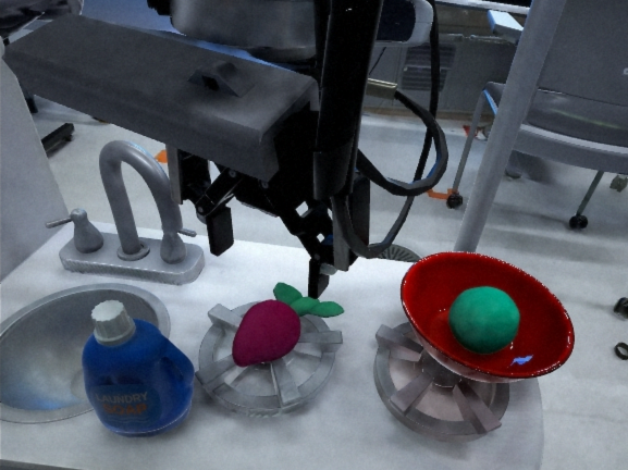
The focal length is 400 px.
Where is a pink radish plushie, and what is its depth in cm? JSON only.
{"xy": [261, 341], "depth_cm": 34.3}
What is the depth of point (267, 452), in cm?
32.7
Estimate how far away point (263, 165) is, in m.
0.134
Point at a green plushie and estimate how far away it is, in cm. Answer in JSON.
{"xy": [496, 326], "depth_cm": 35.6}
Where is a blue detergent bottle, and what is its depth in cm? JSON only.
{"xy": [150, 405], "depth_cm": 29.7}
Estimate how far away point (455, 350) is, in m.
0.393
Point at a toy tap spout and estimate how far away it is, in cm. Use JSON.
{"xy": [158, 189], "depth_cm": 36.9}
